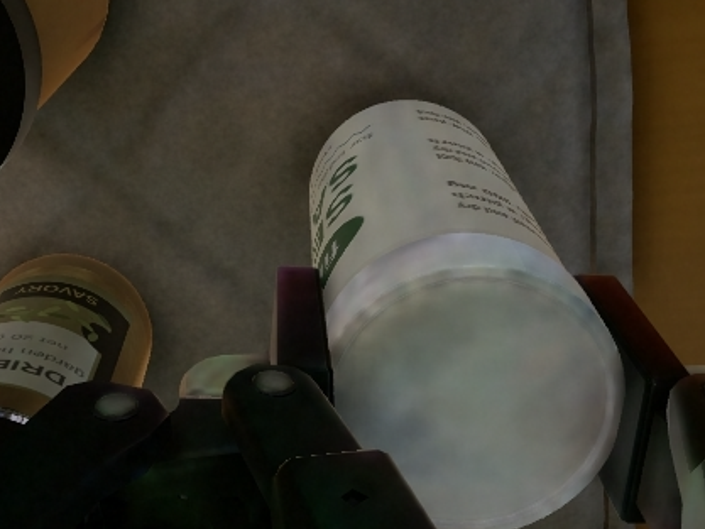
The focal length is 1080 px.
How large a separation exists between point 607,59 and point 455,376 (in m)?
0.116

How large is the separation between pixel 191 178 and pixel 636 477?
0.416ft

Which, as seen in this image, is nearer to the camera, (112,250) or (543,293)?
(543,293)

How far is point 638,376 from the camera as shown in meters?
0.144

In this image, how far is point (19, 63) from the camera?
140 millimetres

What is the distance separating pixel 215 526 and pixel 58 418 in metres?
0.022

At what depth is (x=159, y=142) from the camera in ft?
0.770

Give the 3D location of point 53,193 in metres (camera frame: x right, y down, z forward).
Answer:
(-0.067, -0.016, 0.237)

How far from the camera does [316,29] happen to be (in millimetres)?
228

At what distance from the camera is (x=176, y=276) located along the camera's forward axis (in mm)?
246

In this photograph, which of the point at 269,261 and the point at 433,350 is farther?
the point at 269,261

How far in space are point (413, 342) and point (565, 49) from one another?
114 millimetres

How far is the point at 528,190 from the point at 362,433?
111mm

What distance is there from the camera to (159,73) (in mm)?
229

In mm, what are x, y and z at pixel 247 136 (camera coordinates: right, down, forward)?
(-23, -28, 235)

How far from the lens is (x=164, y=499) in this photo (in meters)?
0.123

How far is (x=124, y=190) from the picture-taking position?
239 millimetres

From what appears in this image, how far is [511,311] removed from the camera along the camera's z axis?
0.467ft

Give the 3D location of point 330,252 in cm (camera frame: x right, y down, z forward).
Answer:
(-0.3, -0.2, 17.1)

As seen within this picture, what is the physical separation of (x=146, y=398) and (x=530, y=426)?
5.5 cm

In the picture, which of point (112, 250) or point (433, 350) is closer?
point (433, 350)
